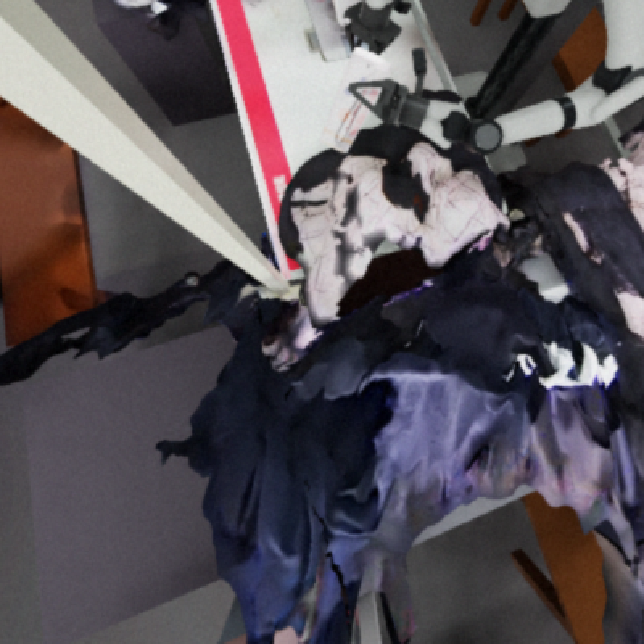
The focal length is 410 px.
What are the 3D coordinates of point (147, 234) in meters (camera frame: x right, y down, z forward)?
(-0.662, -0.377, 1.672)

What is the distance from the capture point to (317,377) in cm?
81.9

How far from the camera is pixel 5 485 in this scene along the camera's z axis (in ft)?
5.496

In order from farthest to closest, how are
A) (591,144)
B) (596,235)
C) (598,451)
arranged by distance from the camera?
(591,144)
(596,235)
(598,451)

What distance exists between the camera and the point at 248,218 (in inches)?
65.35

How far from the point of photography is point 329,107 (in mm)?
905

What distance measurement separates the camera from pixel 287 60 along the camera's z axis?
910mm

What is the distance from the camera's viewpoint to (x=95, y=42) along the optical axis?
1.692 metres

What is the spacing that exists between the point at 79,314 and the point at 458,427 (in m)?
0.833

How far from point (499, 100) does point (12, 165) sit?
1509 millimetres

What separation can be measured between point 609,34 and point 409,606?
1043 mm

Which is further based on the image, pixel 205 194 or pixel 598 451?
pixel 598 451

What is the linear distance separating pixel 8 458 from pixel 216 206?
1662 mm

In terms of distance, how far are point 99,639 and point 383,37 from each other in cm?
188.1

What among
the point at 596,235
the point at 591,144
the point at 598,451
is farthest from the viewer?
the point at 591,144

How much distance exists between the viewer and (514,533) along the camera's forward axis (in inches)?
63.63

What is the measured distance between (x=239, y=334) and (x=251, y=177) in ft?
3.246

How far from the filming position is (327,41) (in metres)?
0.906

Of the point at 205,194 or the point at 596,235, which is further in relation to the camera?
the point at 596,235

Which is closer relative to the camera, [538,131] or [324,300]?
[538,131]

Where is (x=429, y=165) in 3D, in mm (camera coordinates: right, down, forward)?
(220, -323, 762)

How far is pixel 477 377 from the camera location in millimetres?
765

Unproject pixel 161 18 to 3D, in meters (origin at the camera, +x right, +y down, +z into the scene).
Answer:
(-0.472, -0.891, 1.076)
